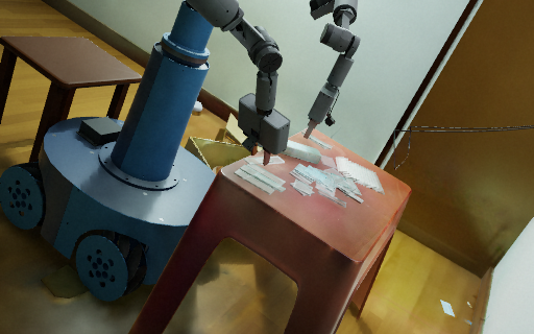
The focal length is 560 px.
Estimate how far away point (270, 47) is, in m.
1.184
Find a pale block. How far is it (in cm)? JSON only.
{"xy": [294, 150], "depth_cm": 154.3}
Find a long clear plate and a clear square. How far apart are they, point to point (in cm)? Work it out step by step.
Long clear plate: at (253, 167), depth: about 138.1 cm
Clear square: at (296, 184), depth: about 139.3 cm
Difference across the image: about 11.4 cm
Depth difference = 139.3 - 138.1 = 1.2 cm
Distance = sqrt(difference across the image^2 + depth difference^2) = sqrt(11.4^2 + 1.2^2) = 11.5 cm
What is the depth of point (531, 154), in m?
2.416
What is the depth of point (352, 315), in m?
1.957
